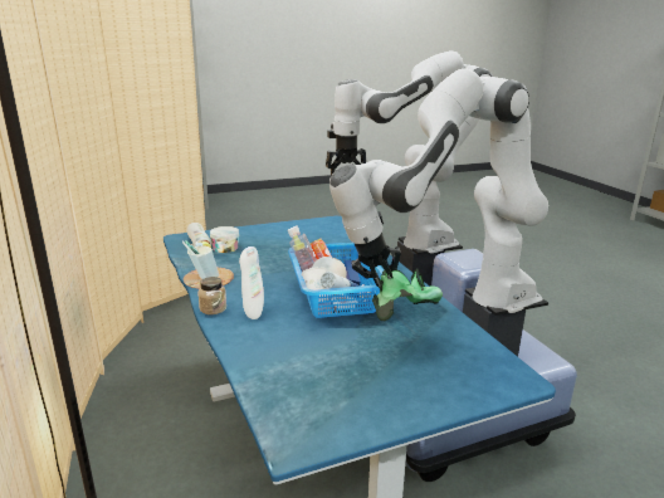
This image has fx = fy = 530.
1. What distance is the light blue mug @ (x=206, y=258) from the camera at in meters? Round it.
1.8 m
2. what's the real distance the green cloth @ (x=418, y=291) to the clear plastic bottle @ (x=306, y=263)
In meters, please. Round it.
0.4 m
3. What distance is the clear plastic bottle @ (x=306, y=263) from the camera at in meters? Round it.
1.7 m
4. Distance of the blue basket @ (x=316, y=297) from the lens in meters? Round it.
1.5 m
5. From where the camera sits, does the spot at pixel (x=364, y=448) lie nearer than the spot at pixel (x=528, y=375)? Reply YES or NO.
YES
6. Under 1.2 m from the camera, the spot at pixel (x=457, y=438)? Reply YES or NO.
NO
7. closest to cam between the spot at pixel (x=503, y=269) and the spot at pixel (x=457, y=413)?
the spot at pixel (x=457, y=413)
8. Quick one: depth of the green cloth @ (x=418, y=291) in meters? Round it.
1.4 m
